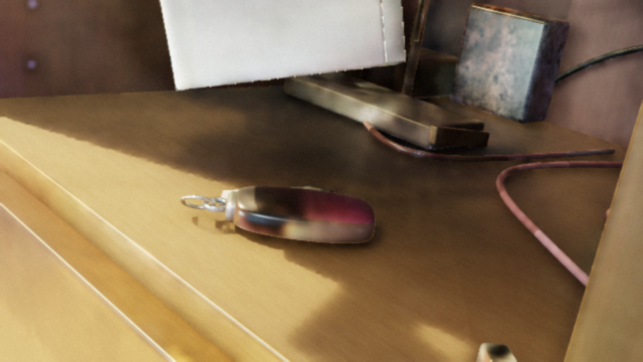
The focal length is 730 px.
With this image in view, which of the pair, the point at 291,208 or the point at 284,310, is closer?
the point at 284,310

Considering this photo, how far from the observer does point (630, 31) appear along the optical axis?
486 millimetres

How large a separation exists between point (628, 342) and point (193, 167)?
0.765 ft

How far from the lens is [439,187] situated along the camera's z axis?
1.162 ft

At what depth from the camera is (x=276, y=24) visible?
25.3 centimetres

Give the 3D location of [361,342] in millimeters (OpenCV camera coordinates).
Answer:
(11, 46, 210)

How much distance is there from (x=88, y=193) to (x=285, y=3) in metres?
0.107

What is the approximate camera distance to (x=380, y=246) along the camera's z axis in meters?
0.276

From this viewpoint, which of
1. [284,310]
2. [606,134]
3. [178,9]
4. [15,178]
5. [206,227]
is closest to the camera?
[284,310]

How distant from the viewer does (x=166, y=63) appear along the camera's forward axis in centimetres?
44.8

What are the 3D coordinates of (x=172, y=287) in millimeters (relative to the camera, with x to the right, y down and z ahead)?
(-48, 34, 233)

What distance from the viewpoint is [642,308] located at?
0.124 m

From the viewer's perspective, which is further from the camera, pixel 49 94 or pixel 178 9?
pixel 49 94

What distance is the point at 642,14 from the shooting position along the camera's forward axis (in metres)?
0.479

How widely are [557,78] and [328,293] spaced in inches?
13.61

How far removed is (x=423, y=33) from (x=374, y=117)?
199mm

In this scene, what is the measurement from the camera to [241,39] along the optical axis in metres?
0.253
